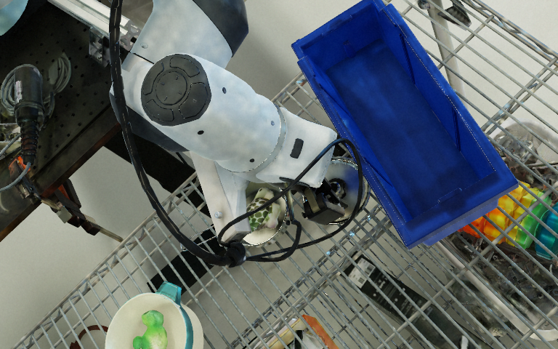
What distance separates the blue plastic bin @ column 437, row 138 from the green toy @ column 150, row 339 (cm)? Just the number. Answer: 47.1
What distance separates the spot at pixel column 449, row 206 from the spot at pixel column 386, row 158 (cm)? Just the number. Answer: 19.9
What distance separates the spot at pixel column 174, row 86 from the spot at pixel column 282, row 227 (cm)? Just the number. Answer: 34.5
